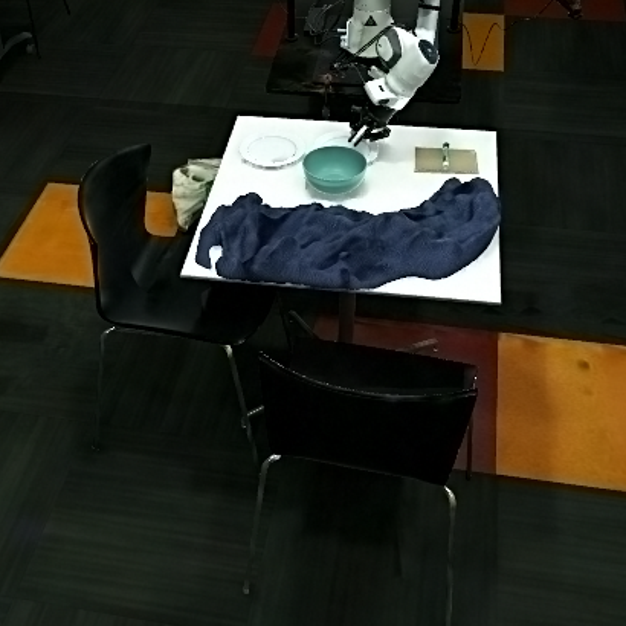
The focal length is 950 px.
**Need depth of the dark blue cloth at (341, 242) from the camera.
A. 4.67 metres B. 2.29 metres**
B

**Q: distance between the white plate at (266, 154) and the teal bowl at (324, 174)?
A. 0.19 metres B. 0.41 metres**
A

**How much distance separates the camera from the chair at (174, 306)?
A. 5.55 metres B. 2.64 metres**
B

